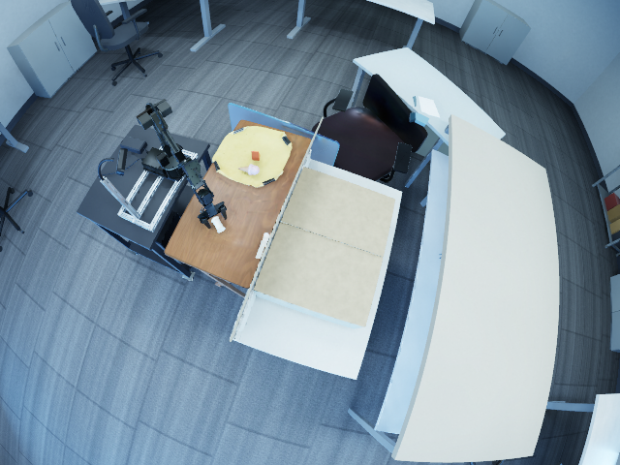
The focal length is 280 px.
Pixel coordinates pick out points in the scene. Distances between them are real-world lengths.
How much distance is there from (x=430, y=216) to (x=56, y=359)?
2.530m

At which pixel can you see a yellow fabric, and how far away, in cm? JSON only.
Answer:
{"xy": [270, 141], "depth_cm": 109.7}

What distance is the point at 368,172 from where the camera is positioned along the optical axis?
1413 mm

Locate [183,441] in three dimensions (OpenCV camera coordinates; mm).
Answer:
(-726, 1199, 1156)

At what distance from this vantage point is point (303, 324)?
0.954 metres

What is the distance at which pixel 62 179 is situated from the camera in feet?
5.428

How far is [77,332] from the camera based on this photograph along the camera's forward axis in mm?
1279

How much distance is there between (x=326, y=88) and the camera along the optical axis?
7.450 feet

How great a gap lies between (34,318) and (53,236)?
0.644 meters

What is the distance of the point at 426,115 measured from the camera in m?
1.416

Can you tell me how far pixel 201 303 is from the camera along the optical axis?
148.5 centimetres

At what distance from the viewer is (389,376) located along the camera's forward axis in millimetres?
1441

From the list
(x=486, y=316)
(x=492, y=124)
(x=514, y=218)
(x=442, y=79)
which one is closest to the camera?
(x=486, y=316)

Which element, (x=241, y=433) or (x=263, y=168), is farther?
(x=241, y=433)

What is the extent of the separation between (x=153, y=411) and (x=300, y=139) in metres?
1.681

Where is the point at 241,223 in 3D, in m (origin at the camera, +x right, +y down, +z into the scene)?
(-0.240, -0.032, 0.952)

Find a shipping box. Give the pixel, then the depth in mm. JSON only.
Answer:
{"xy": [313, 265], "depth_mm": 899}

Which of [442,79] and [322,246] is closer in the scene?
[322,246]

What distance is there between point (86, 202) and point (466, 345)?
1.664 meters
